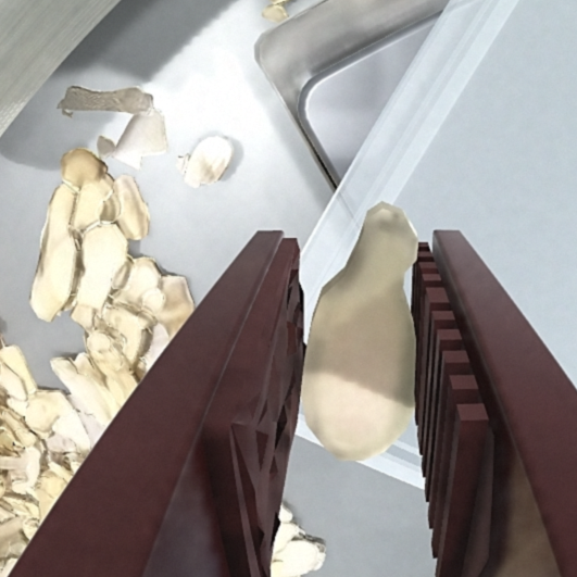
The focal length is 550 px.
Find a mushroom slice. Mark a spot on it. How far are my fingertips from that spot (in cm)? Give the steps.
Where the fingertips would meet: at (358, 304), depth ≈ 7.9 cm
Mushroom slice: at (366, 415), depth ≈ 7.2 cm
Ahead = object depth - fingertip depth = 7.2 - 7.9 = -0.7 cm
Right of the fingertips ≈ 0.1 cm
Down from the fingertips ≈ 1.5 cm
Total distance = √(ahead² + right² + down²) = √((-0.7)² + 0.1² + 1.5²) = 1.7 cm
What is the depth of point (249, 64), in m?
0.220
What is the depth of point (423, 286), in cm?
6.1
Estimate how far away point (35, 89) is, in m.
0.185
